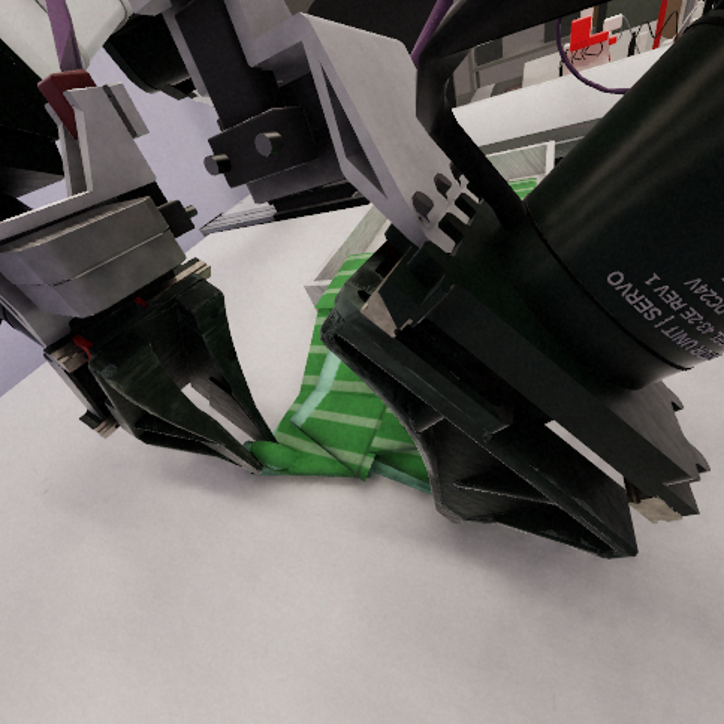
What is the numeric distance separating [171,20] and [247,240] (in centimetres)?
61.1

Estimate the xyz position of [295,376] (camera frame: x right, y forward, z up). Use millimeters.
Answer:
(-59, 304, -10)

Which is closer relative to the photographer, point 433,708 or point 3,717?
point 433,708

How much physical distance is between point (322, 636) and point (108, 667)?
121 mm

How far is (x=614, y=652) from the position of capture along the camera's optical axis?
0.128 m

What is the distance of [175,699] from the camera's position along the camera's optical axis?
6.63 inches

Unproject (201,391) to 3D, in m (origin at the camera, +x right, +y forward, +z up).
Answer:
(-0.112, 0.239, -0.018)

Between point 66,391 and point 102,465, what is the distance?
0.635 feet

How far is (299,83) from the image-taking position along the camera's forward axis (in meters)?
0.074

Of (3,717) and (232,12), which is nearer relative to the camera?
(232,12)

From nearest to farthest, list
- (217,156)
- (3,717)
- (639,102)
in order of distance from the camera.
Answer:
(639,102) → (217,156) → (3,717)

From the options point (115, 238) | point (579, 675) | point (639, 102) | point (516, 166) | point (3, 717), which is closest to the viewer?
point (639, 102)

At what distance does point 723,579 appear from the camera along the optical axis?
130 millimetres

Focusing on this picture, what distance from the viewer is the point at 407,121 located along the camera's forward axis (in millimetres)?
81

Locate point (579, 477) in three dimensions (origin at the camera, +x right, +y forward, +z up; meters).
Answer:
(0.059, 0.089, -0.031)

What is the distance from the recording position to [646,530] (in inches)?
5.84

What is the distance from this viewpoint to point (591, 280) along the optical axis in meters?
0.062

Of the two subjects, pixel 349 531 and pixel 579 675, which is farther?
pixel 349 531

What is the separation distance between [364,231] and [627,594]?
1.321ft

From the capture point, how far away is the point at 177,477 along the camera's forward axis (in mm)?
266

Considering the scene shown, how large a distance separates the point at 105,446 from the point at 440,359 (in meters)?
0.364

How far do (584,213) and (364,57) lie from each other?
59mm

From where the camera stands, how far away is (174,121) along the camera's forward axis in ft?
2.369
